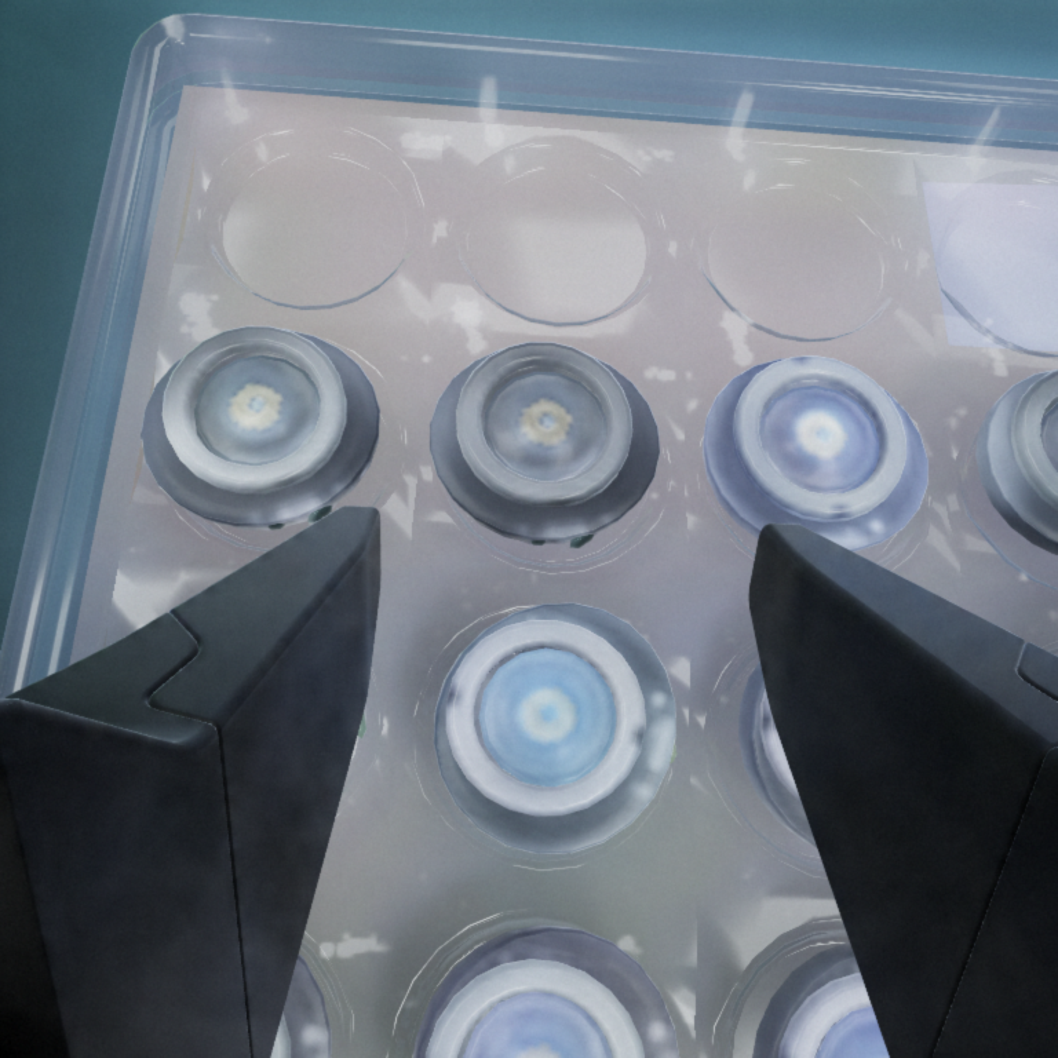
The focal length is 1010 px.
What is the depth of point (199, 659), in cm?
7.0
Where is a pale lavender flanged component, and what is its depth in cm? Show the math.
Pixel: (781, 462)
Edge pixels: (704, 435), (928, 467)
Apparent size = √((928 − 704)² + (467 − 435)²) = 226 px
Real size ≈ 3.9 cm
Distance from the camera = focal length × real size ÷ apparent size = 1010 × 3.9 ÷ 226 = 17.4 cm
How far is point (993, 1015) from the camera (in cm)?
7.0
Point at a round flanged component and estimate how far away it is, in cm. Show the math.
Pixel: (216, 437)
Edge pixels: (147, 402), (373, 454)
Apparent size = √((373 − 147)² + (454 − 402)²) = 232 px
Real size ≈ 3.9 cm
Distance from the camera = focal length × real size ÷ apparent size = 1010 × 3.9 ÷ 232 = 17.0 cm
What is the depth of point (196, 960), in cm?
6.2
